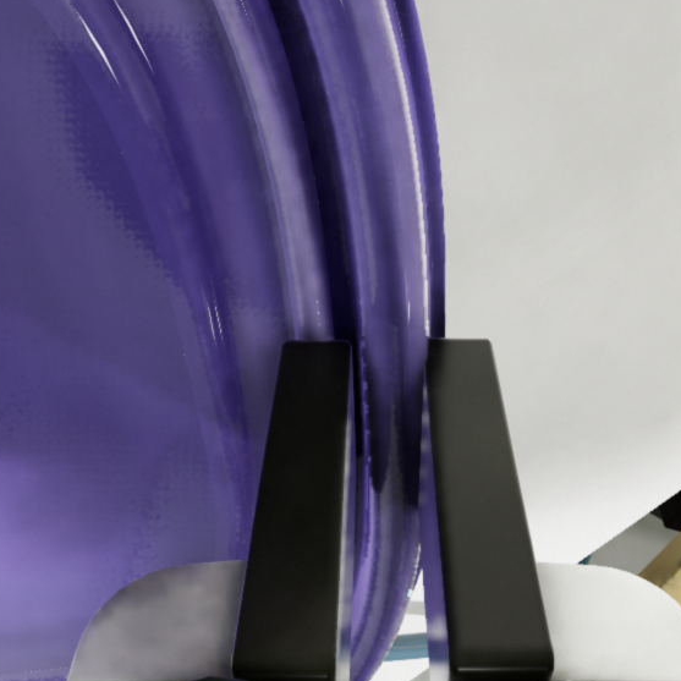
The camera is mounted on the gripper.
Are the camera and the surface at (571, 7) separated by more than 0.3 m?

no

